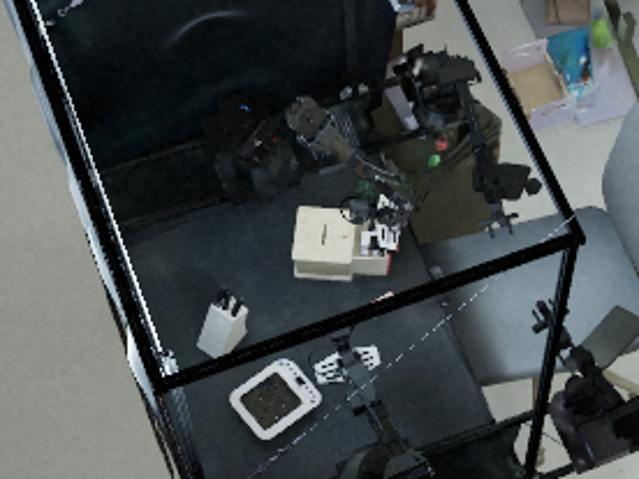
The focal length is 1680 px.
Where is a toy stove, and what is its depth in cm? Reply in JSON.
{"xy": [272, 408], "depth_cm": 407.2}
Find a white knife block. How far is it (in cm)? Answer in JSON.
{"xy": [228, 336], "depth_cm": 409.3}
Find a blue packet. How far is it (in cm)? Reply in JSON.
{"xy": [570, 65], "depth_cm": 543.3}
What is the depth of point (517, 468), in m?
4.072
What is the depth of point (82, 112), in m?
4.126
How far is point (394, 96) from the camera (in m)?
4.741
